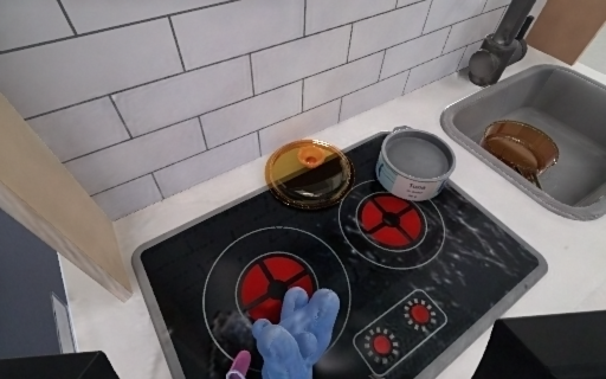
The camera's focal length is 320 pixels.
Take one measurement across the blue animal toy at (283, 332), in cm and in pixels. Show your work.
Actual span ≈ 4.9 cm
Edges: (252, 332), (332, 332)
Span in pixels = 332 − 252 = 80 px
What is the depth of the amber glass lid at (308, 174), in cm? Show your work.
Actual span ≈ 8.4 cm
Edges: (265, 174), (354, 174)
Span in pixels = 354 − 265 = 89 px
Depth = focal length × actual span ÷ span in pixels = 320 × 8.4 ÷ 89 = 30.2 cm
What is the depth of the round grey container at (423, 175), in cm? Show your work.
Actual span ≈ 6.2 cm
Edges: (378, 155), (450, 174)
Span in pixels = √((450 − 378)² + (174 − 155)²) = 74 px
Depth = focal length × actual span ÷ span in pixels = 320 × 6.2 ÷ 74 = 26.8 cm
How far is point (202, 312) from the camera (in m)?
0.224
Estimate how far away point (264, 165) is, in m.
0.316
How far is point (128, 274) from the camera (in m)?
0.244
